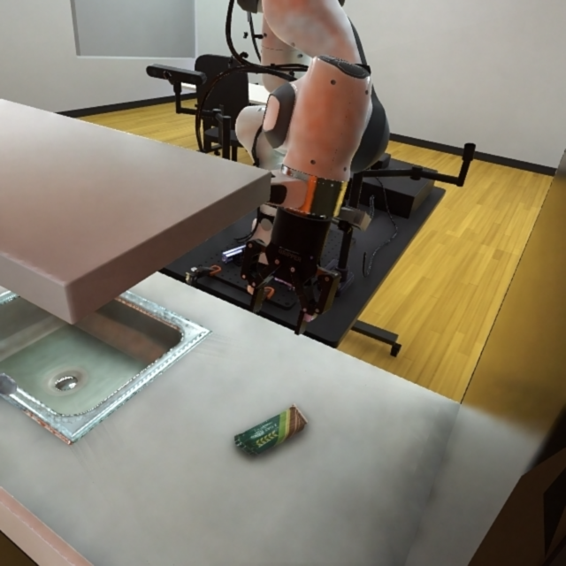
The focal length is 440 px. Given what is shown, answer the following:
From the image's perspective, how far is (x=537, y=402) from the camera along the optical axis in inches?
6.09

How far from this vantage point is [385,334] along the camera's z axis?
90.46 inches

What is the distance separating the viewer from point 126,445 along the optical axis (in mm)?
728

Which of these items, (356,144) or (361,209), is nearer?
(356,144)

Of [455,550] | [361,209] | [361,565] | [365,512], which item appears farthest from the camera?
[361,209]

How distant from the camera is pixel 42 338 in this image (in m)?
1.095

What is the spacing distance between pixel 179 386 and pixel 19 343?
19.33 inches

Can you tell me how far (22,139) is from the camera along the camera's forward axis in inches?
15.93

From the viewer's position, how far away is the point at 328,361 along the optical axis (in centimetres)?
94.1

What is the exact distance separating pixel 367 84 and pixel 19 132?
0.367 m

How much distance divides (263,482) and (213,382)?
23.2cm

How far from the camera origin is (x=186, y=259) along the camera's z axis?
1274 millimetres

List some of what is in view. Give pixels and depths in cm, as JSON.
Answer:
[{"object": "green snack bar packet", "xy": [273, 425], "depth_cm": 76.4}]

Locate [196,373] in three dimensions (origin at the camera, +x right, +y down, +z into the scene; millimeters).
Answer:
(-171, 179, 879)

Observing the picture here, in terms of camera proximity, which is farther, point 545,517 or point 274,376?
point 274,376

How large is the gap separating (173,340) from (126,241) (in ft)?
2.600

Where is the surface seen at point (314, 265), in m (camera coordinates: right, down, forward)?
(0.042, -0.023, 0.587)

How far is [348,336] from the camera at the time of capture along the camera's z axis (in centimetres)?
240.1
